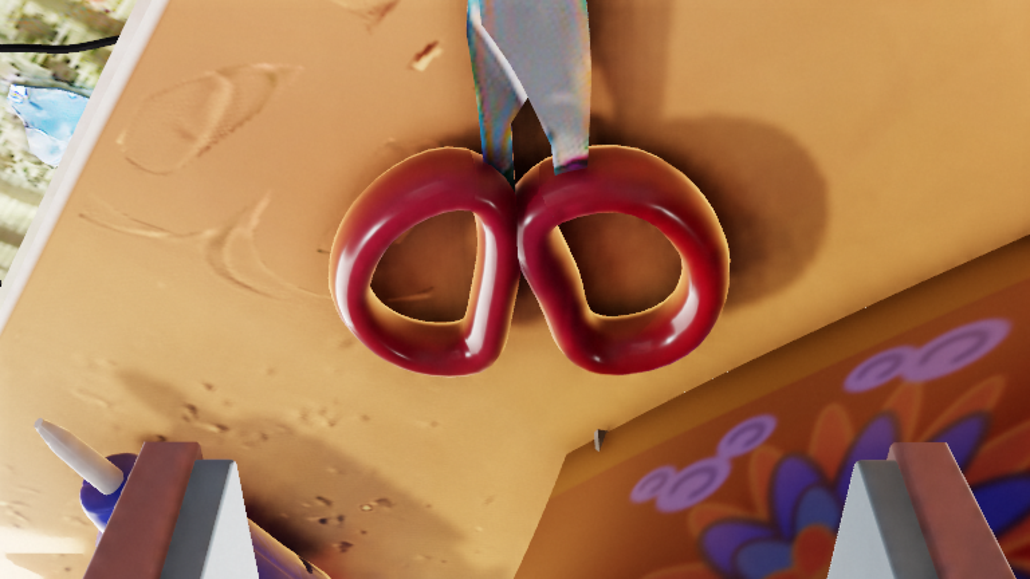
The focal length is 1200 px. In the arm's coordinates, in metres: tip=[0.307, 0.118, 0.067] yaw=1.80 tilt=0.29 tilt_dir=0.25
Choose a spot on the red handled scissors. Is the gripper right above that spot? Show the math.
Red handled scissors: at (519, 60)
Where the gripper would land: above the image
Error right in the image ≈ -0.001 m
Error up in the image ≈ -0.026 m
Image right, in the arm's axes = (cos(yaw), sin(yaw)) = (cos(1.80), sin(1.80)) = (-0.227, 0.974)
Image up, in the arm's axes = (-sin(yaw), cos(yaw)) = (-0.974, -0.227)
Move = error right × image right + error up × image up = -0.001 × (-0.227, 0.974) + (-0.026) × (-0.974, -0.227) = (0.026, 0.005) m
New position = tip + move = (0.307, 0.118) + (0.026, 0.005) = (0.333, 0.123) m
Length of the move = √(0.026² + 0.005²) = 0.026 m
Lined up (within 0.02 m)? 0.026 ≥ 0.02, so no
